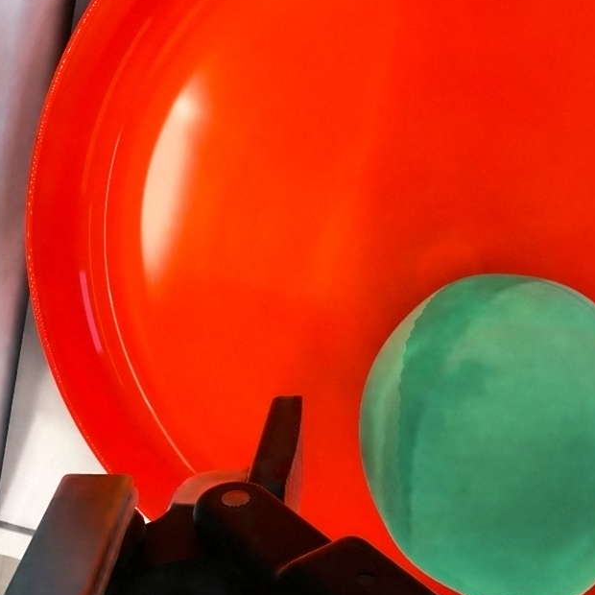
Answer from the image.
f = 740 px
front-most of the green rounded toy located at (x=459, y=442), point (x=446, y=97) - the green rounded toy located at (x=459, y=442)
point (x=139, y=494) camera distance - 18.0 cm
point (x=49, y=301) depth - 16.9 cm
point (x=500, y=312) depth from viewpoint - 13.4 cm
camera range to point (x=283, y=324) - 18.0 cm
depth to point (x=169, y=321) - 18.4 cm
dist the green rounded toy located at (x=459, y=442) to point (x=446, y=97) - 7.7 cm
